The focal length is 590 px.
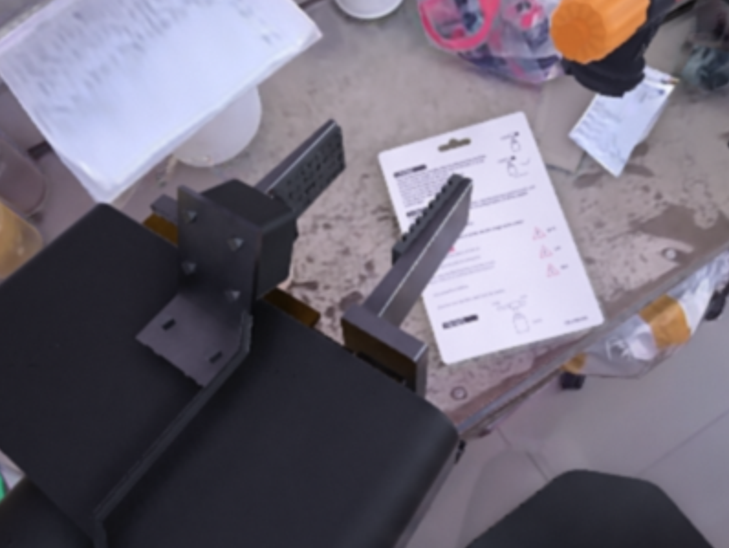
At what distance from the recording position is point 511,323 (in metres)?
0.50

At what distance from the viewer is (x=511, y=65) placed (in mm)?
584

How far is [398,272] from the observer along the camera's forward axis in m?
0.18

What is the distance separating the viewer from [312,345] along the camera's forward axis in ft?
0.53

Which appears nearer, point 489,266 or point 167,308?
point 167,308

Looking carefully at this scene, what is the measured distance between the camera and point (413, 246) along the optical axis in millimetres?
189

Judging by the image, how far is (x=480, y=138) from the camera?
1.801 ft

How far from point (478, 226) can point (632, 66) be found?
0.26m

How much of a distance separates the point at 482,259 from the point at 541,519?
2.789ft

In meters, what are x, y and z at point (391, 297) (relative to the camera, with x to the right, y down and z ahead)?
(0.008, 0.007, 0.179)

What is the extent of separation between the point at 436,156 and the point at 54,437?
1.473ft

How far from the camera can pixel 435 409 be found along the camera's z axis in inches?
5.85

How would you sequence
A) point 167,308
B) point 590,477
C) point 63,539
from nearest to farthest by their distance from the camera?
point 63,539
point 167,308
point 590,477

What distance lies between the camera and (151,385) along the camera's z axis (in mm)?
155

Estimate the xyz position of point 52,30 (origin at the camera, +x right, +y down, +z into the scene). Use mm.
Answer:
(-242, -189, 456)

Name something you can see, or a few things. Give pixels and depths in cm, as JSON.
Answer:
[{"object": "small white packet", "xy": [614, 127], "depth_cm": 55.6}]

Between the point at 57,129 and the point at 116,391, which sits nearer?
the point at 116,391

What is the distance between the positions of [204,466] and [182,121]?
1.105 ft
